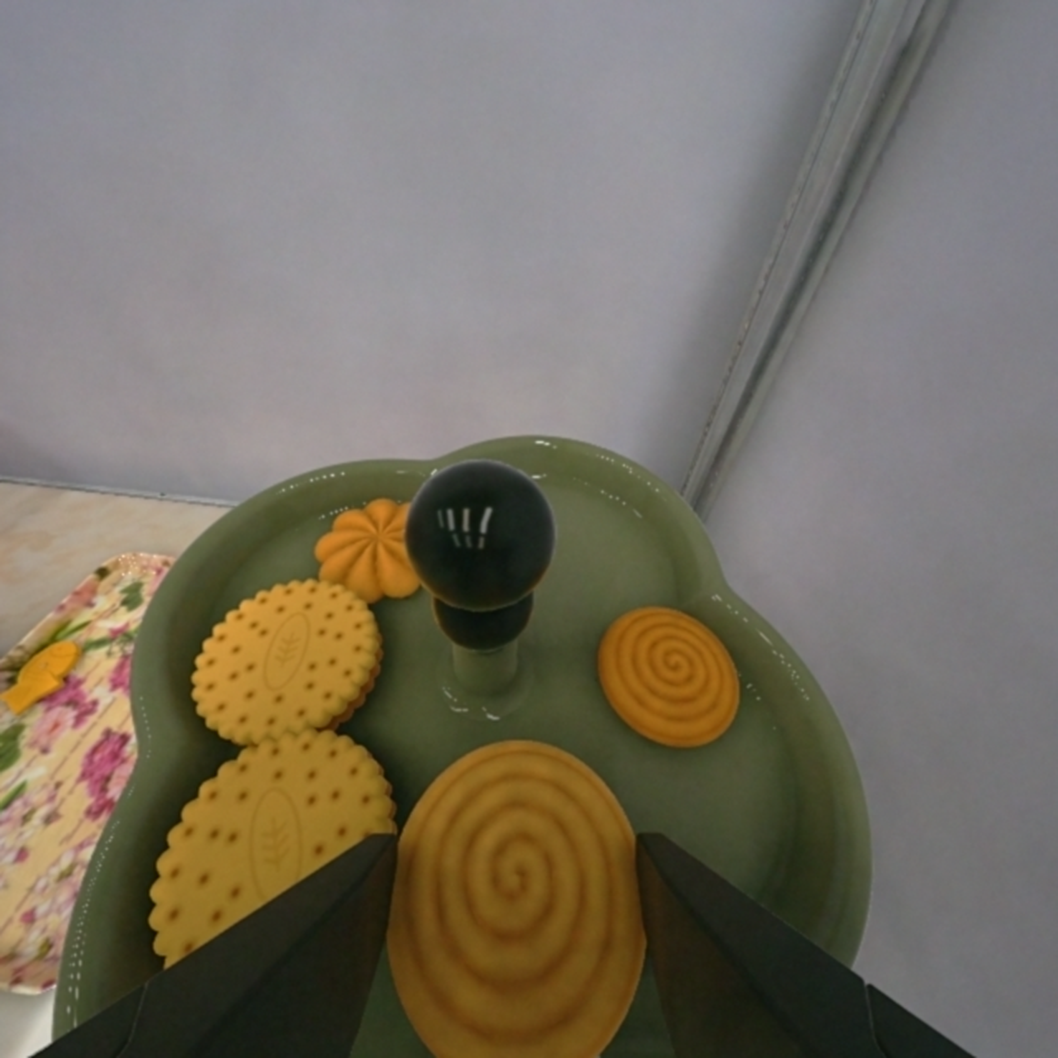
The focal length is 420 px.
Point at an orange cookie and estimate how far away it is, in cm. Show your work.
Position in the image: (486, 857)
Endpoints: (392, 899), (639, 899)
Span in the image = 639 - 392 = 247 px
Physical span: about 3.8 cm
Depth = focal length * physical span / span in the image = 420 * 3.8 / 247 = 6.5 cm
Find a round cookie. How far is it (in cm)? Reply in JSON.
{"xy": [321, 673], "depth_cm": 11.5}
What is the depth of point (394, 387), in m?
0.404
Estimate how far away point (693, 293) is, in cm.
32.2
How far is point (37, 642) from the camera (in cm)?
37.6
